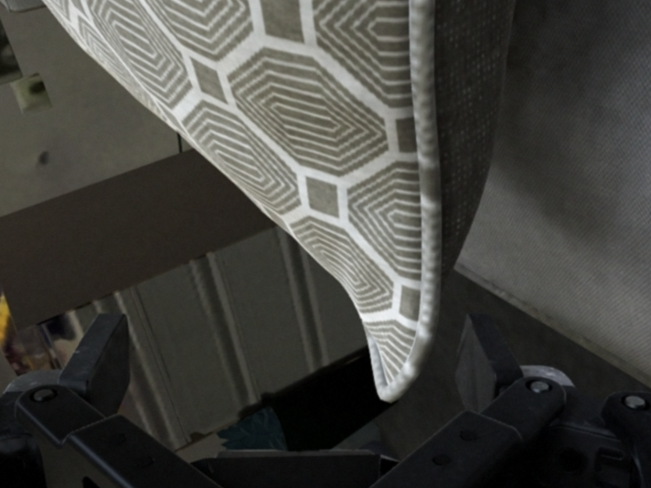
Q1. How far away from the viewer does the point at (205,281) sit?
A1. 49.3 in

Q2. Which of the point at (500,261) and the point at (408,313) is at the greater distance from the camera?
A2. the point at (500,261)

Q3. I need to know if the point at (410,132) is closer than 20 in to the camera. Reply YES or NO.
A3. YES

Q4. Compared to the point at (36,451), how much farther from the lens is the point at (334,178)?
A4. 2.8 in

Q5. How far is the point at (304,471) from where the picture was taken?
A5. 4.9 in

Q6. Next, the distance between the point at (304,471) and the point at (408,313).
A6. 4.5 in

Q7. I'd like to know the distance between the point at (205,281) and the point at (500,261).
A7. 37.0 in

